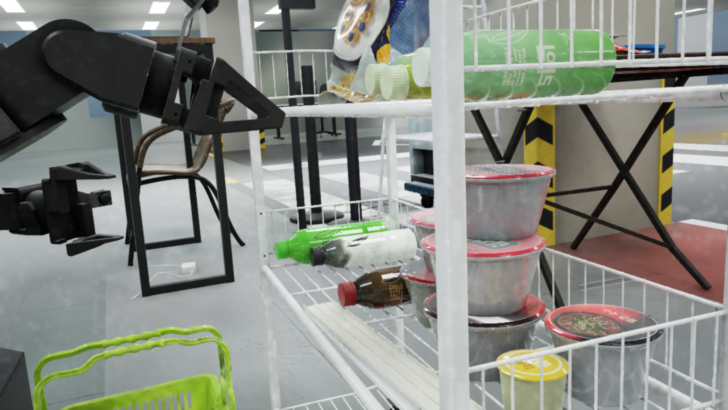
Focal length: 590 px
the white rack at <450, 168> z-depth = 34.9 cm
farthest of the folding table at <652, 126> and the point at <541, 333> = the folding table at <652, 126>
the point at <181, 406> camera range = 131.0 cm
